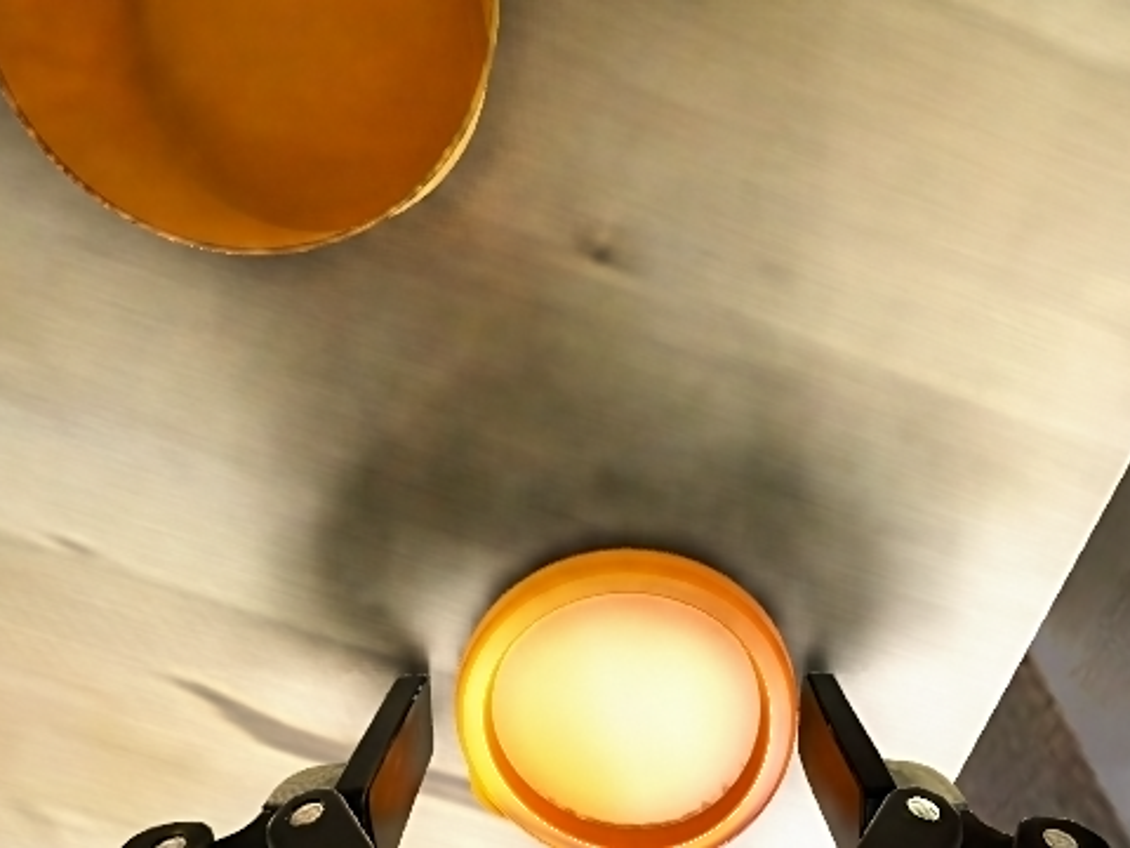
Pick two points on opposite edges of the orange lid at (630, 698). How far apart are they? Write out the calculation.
True size ≈ 7.6 cm
Opposite edges: (454, 698), (795, 698)
Size in pixels = 795 − 454 = 341 px
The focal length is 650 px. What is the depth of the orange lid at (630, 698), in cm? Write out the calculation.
Depth = focal length × true size ÷ size in pixels = 650 × 7.6 ÷ 341 = 14.5 cm
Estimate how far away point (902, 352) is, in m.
0.136
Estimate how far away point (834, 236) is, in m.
0.131
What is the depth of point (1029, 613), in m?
0.149
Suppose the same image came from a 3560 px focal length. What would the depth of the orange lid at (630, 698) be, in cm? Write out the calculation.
Depth = focal length × true size ÷ size in pixels = 3560 × 7.6 ÷ 341 = 79.3 cm
